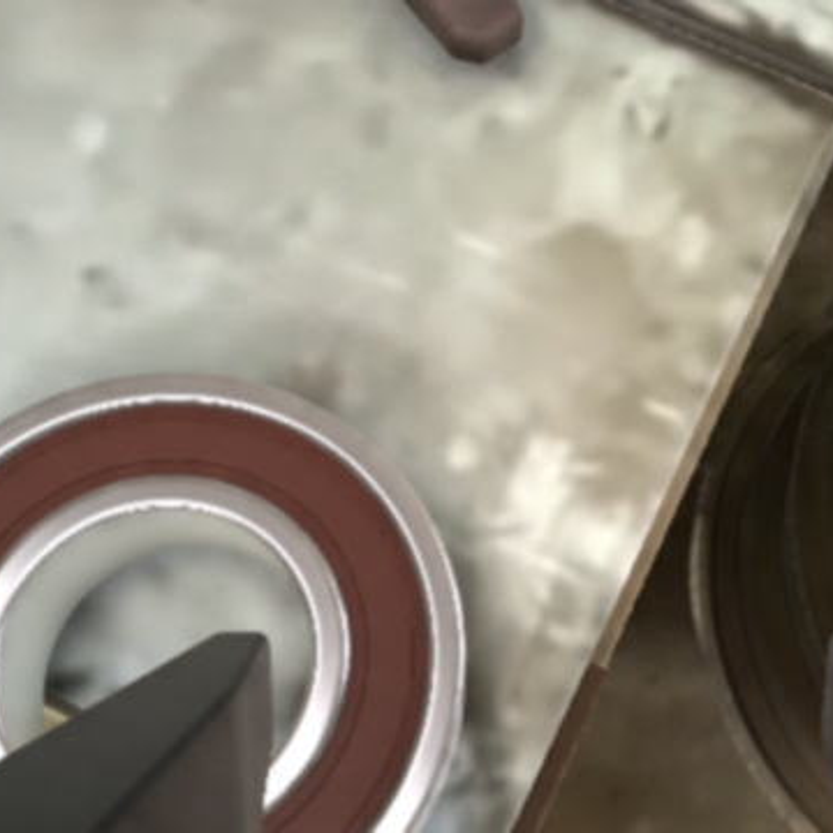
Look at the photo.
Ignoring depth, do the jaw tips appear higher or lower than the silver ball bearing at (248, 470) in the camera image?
In the camera image, the jaw tips appear lower than the silver ball bearing at (248, 470).
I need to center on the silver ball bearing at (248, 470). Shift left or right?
left
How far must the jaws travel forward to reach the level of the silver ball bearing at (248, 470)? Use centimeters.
12.0 centimeters or so.
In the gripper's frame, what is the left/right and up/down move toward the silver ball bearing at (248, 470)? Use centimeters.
The gripper should go 4.5 centimeters to the left and 2.2 centimeters down.
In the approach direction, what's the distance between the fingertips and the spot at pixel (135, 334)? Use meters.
It's 0.162 meters.
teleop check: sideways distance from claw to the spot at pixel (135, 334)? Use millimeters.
About 73 millimeters to the left, I think.
